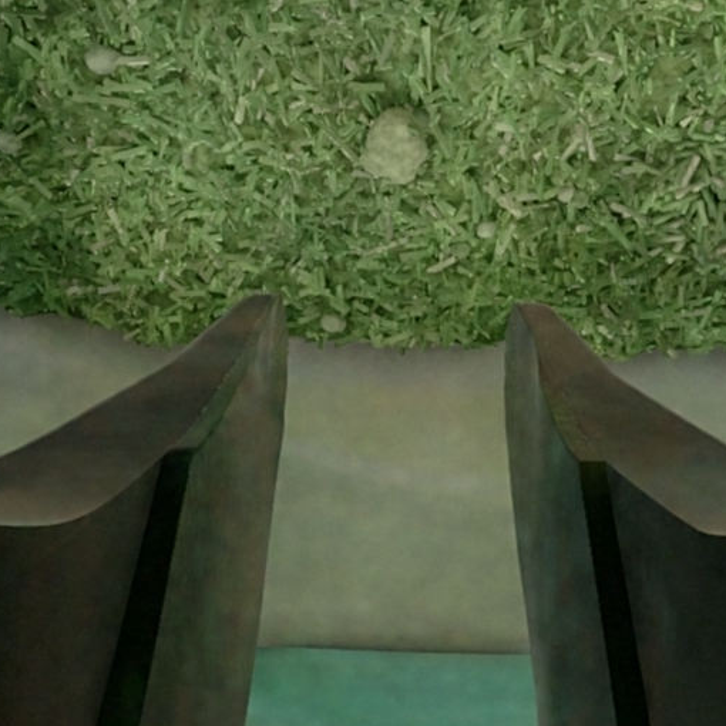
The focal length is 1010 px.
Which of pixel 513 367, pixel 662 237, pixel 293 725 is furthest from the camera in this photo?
pixel 662 237

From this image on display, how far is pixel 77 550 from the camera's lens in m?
0.066

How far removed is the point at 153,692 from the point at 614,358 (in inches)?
8.31

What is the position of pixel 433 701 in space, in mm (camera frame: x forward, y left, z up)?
(210, -15, -70)

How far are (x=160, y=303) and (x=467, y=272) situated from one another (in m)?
0.079

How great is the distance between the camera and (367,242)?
24.6cm

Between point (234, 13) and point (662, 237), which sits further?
point (662, 237)

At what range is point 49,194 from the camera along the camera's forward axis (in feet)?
0.773

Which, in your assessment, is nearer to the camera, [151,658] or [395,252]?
[151,658]

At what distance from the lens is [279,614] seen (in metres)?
0.233

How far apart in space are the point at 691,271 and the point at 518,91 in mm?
71

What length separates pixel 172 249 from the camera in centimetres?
24.9

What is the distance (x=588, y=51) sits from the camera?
208 millimetres

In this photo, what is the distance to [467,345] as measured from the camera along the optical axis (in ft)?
0.883

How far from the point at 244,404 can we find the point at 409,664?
0.414 ft

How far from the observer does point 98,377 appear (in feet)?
0.860

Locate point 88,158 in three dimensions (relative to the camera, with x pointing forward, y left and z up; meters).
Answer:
(0.231, 0.062, 0.046)

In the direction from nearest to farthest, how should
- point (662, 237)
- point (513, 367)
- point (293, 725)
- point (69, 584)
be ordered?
point (69, 584)
point (513, 367)
point (293, 725)
point (662, 237)

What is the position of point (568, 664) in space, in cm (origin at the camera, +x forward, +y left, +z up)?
(9.1, -1.8, -2.7)

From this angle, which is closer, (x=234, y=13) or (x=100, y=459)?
(x=100, y=459)

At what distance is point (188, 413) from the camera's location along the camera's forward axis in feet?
0.316

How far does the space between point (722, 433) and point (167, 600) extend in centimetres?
21.1
